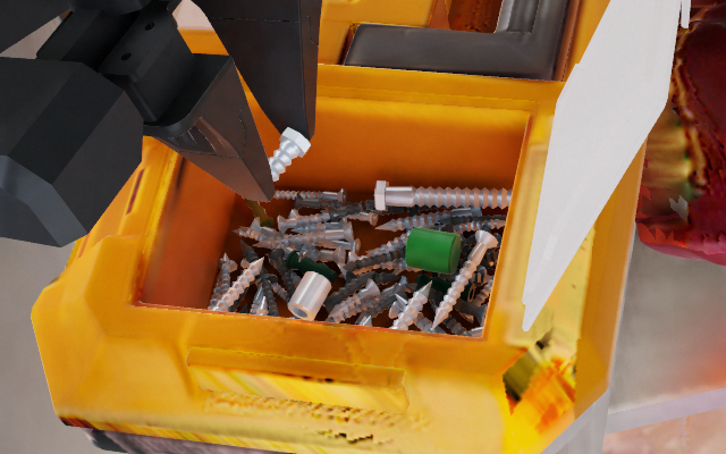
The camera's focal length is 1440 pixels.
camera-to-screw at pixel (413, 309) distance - 508 mm
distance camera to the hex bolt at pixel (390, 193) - 536 mm
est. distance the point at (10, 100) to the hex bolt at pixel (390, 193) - 198 mm
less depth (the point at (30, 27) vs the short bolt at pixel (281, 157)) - The point at (30, 27)
